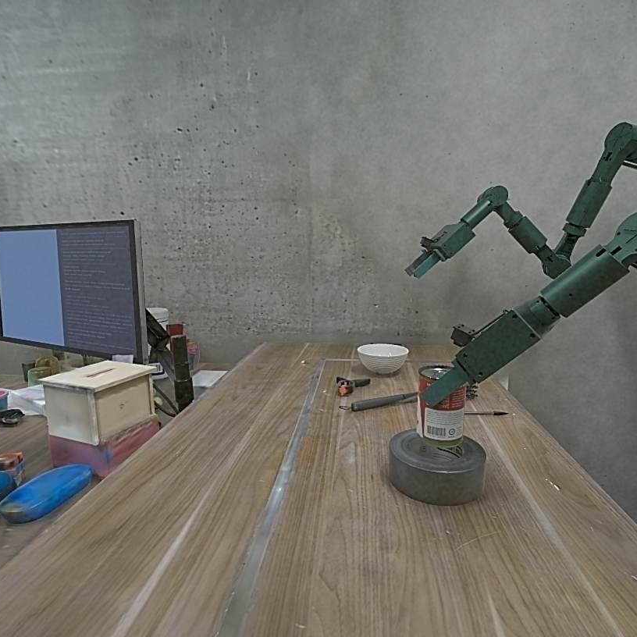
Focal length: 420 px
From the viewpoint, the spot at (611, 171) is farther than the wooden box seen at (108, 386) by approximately 29.5 centimetres.
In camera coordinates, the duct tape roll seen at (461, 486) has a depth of 54.9 centimetres.
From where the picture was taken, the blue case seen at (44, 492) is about 69.6 centimetres away.
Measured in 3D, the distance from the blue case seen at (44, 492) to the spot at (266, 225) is 104.8 centimetres.
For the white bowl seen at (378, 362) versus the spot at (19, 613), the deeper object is the white bowl seen at (378, 362).
